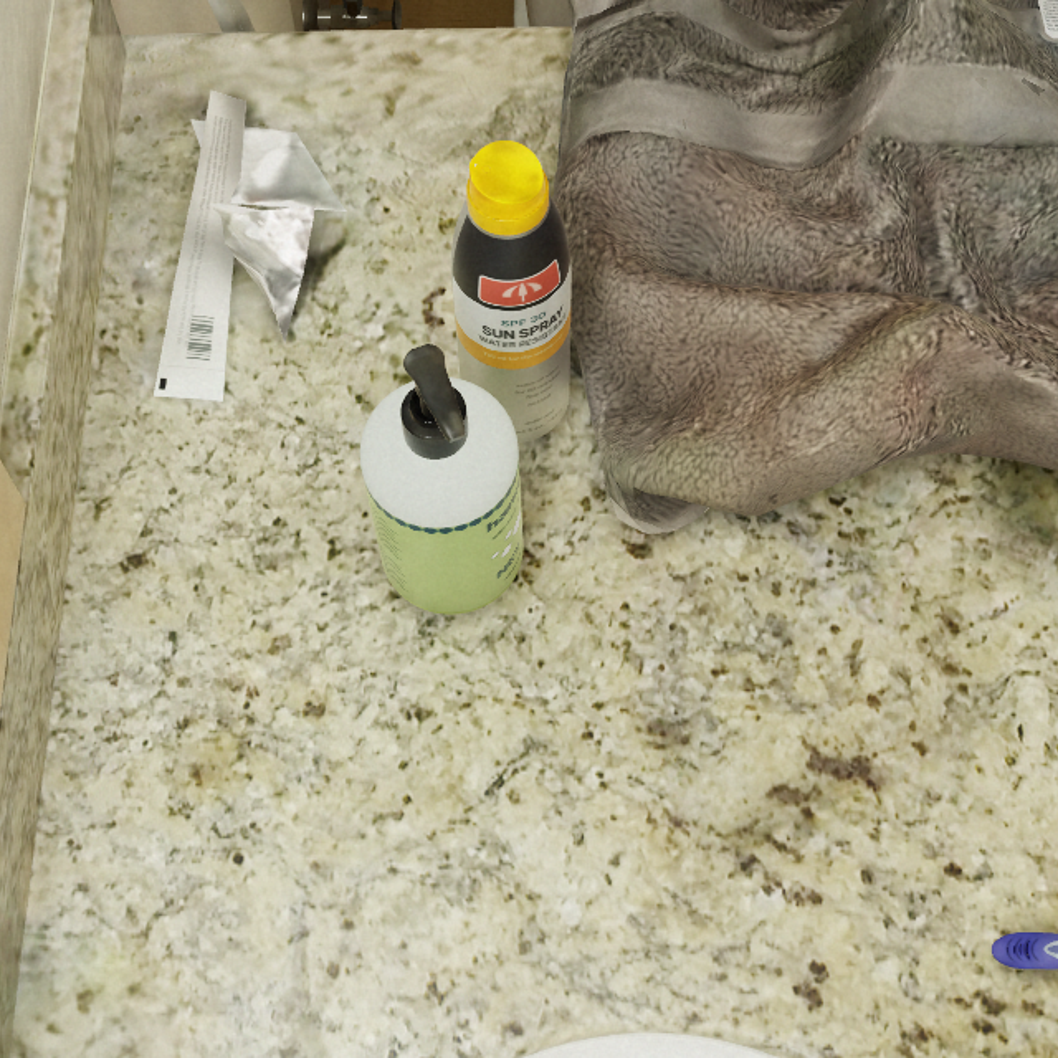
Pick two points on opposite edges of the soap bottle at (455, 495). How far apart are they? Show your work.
True size ≈ 6.5 cm
Edges: (370, 506), (520, 487)
Size in pixels = √((520 − 370)² + (506 − 487)²) = 151 px
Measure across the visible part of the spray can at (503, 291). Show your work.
True size ≈ 5.0 cm
Edges: (453, 291), (569, 291)
Size in pixels = 569 − 453 = 116 px
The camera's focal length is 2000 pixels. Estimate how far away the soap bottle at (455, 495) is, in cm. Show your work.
Distance from the camera = focal length × true size ÷ size in pixels = 2000 × 6.5 ÷ 151 = 86.1 cm
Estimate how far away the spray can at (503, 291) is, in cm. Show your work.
Distance from the camera = focal length × true size ÷ size in pixels = 2000 × 5.0 ÷ 116 = 86.2 cm
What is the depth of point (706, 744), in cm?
89.2
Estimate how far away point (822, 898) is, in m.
0.859
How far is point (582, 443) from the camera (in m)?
0.958
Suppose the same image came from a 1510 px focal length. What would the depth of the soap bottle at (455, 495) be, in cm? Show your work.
Distance from the camera = focal length × true size ÷ size in pixels = 1510 × 6.5 ÷ 151 = 65.0 cm
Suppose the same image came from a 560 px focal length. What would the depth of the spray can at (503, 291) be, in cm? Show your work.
Distance from the camera = focal length × true size ÷ size in pixels = 560 × 5.0 ÷ 116 = 24.1 cm
